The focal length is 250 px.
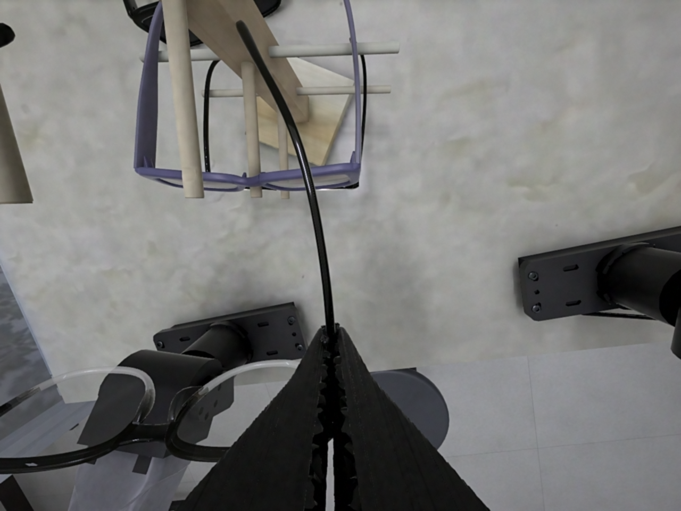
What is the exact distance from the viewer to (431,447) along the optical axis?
0.138ft

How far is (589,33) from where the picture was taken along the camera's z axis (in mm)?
249

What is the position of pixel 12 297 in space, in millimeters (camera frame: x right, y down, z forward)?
(-556, 71, 431)

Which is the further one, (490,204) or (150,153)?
(490,204)

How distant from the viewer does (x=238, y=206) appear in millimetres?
318

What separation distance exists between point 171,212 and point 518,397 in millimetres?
1474

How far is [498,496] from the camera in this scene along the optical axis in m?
1.26

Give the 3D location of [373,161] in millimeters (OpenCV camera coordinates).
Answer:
(38, -108, 292)

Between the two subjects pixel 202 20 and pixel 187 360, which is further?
pixel 187 360

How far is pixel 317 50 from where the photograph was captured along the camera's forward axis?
0.515 feet

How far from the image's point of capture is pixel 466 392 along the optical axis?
115.9 centimetres

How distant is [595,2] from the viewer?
24.3 cm

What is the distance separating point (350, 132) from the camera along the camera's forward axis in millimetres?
288

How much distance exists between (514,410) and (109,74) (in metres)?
1.65

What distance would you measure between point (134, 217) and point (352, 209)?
11.27 inches

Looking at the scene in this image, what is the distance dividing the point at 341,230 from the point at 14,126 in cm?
43.7

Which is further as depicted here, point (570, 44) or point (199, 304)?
point (199, 304)
